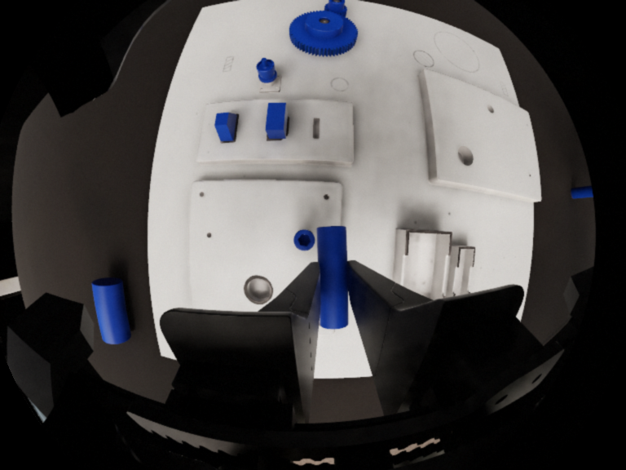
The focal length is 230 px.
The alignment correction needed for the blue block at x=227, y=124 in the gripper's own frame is 6.5 cm left and 7.9 cm up.
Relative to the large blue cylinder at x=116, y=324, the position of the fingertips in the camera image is higher.
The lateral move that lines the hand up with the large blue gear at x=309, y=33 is 1.0 cm left.
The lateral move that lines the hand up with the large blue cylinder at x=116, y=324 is 18.7 cm left.
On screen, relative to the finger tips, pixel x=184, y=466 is lower.
